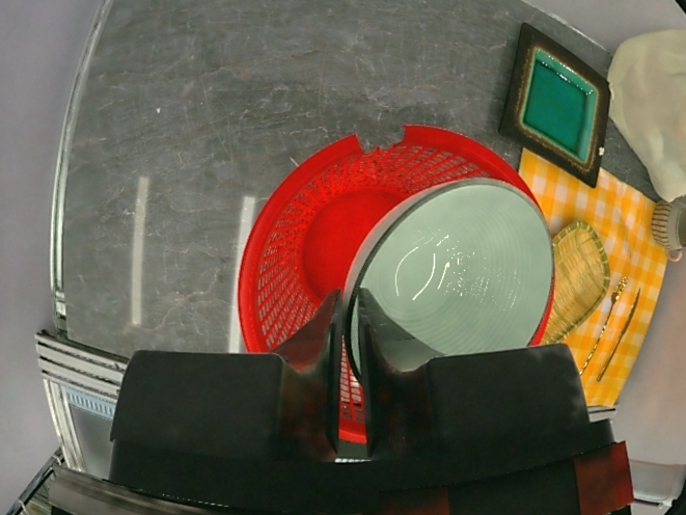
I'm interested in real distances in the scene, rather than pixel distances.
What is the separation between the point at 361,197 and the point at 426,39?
25.1cm

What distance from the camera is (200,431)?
0.101ft

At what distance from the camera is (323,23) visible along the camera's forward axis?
15.52 inches

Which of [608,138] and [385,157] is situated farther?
[608,138]

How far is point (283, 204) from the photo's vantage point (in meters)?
0.219

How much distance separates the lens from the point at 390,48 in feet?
1.341

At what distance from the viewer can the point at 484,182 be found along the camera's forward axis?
12.4 cm

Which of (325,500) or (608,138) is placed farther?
(608,138)

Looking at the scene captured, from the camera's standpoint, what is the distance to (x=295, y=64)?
1.320 feet

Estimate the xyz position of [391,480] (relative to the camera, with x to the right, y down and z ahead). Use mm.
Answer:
(5, 20, 27)

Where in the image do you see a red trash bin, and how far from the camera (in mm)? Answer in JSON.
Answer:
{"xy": [327, 237], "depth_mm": 443}

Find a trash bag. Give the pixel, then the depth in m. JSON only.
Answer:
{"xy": [661, 69], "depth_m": 0.322}

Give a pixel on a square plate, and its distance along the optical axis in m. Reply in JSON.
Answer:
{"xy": [566, 88], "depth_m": 0.432}

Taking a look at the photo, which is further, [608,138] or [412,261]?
[608,138]

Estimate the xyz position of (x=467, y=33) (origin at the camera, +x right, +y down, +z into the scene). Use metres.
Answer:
(0.185, -0.333, 0.412)

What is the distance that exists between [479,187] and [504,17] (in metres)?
0.493

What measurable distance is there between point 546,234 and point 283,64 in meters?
0.395

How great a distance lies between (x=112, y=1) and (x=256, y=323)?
21.87 inches

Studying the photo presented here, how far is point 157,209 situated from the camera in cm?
41.8

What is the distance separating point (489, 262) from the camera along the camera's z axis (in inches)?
7.14

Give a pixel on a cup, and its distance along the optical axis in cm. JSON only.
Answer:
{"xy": [669, 220], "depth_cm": 43.9}
